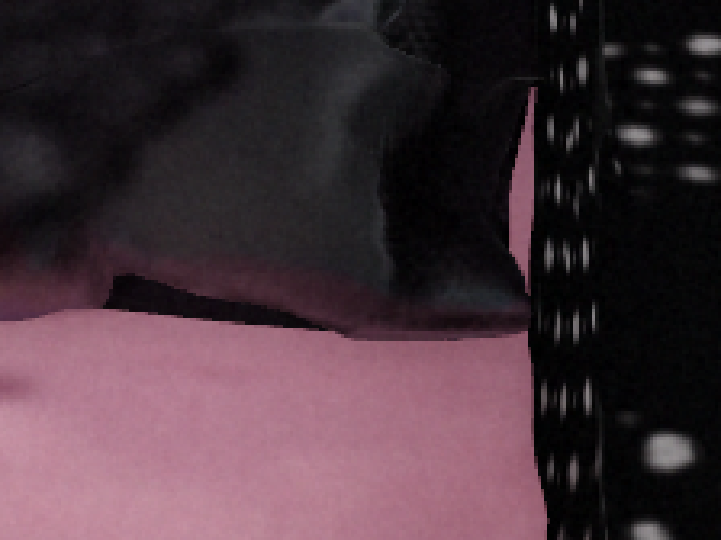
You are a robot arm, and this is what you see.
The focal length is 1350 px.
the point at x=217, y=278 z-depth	252 mm
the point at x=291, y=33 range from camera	272 mm
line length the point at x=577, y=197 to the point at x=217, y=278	76 mm
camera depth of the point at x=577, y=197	274 mm
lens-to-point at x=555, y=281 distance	268 mm
